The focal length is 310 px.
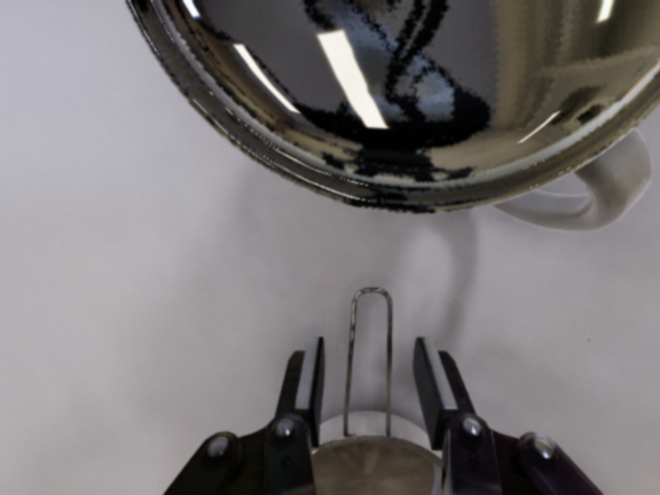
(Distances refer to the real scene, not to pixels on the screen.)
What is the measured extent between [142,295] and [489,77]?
0.585 ft

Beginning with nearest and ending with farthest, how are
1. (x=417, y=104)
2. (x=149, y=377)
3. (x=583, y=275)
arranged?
1. (x=417, y=104)
2. (x=583, y=275)
3. (x=149, y=377)

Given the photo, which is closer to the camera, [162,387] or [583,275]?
[583,275]

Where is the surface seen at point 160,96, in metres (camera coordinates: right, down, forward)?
(-0.077, -0.070, 0.148)

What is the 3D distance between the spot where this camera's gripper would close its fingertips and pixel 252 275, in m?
0.07

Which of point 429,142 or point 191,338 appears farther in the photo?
point 191,338

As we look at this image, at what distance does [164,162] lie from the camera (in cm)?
15.3

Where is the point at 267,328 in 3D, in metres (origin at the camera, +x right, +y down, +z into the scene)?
(-0.031, 0.042, 0.163)

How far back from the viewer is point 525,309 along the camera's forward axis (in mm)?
151

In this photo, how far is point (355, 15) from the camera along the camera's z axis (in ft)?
0.13

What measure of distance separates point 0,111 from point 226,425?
190 millimetres

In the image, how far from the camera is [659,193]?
0.447ft

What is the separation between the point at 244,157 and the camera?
15.0cm

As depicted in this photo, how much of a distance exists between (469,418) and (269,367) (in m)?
0.11

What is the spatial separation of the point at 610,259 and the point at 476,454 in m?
0.13

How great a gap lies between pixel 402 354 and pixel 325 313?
0.152ft

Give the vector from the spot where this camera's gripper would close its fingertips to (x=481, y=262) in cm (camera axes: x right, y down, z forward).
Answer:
(5.8, -3.8, 1.0)

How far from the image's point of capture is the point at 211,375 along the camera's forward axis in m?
0.17

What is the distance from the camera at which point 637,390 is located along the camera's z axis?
153 millimetres

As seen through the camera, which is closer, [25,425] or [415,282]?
[415,282]

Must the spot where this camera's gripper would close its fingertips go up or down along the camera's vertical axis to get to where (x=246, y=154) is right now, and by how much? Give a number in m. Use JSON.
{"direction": "up", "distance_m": 0.061}

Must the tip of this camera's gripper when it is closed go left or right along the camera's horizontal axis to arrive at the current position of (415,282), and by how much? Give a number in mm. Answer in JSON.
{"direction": "right", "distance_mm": 26}

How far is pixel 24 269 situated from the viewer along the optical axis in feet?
0.55

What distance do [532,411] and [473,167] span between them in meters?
0.18

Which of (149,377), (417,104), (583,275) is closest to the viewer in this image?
(417,104)

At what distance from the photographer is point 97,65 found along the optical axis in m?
0.15

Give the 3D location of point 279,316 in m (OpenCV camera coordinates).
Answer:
(-0.025, 0.036, 0.162)
